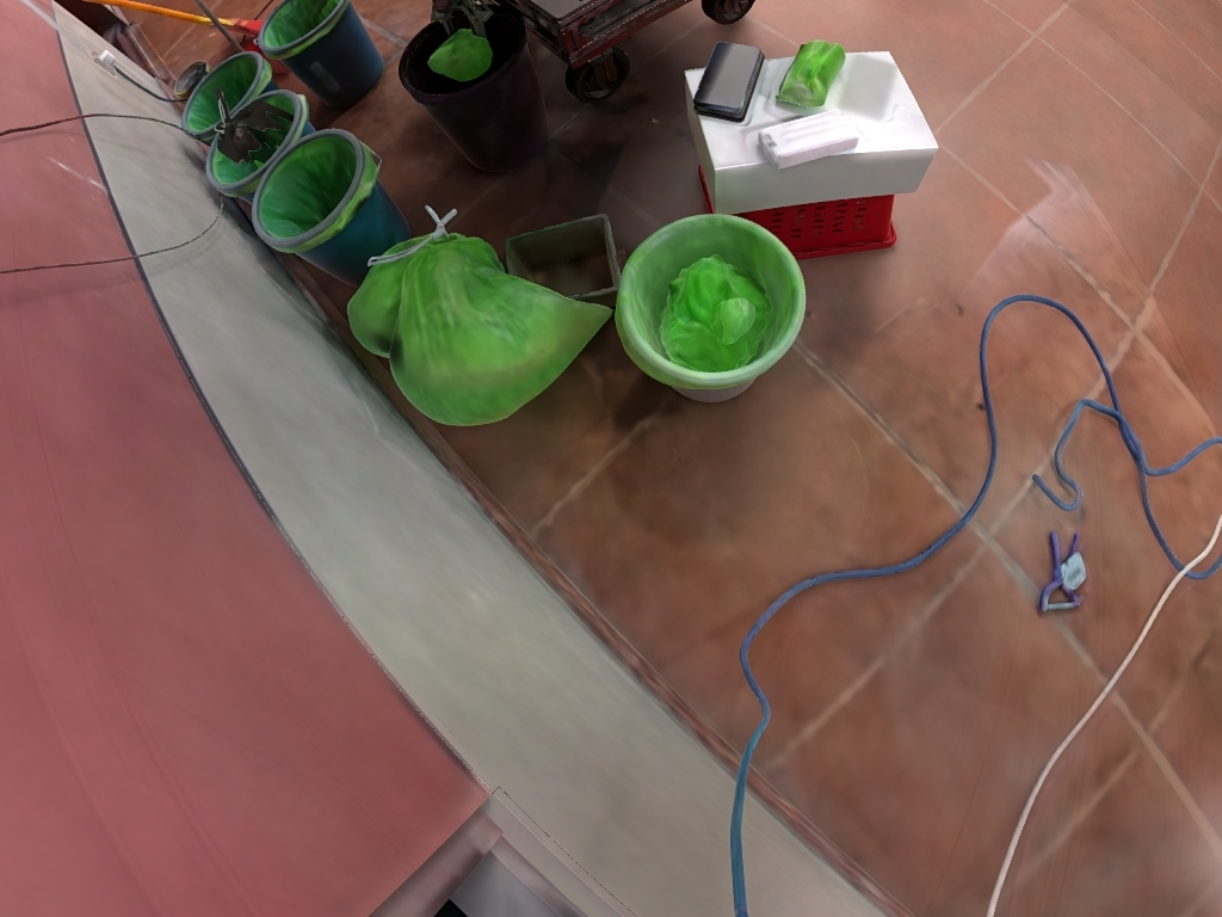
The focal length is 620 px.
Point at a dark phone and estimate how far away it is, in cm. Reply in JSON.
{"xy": [734, 85], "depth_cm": 80.5}
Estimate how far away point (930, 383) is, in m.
1.042
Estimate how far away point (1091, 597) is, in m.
0.928
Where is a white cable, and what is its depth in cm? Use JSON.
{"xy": [998, 888], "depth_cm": 79.0}
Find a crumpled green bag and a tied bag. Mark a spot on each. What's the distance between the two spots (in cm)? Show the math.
Crumpled green bag: at (713, 303), depth ≈ 91.1 cm
Tied bag: at (498, 364), depth ≈ 90.5 cm
Offset in the image plane ≈ 33.6 cm
Depth offset = 91.1 − 90.5 = 0.6 cm
Total distance = √(offset in the image plane² + depth offset²) = √(33.6² + 0.6²) = 33.6 cm
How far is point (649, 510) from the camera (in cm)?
109.2
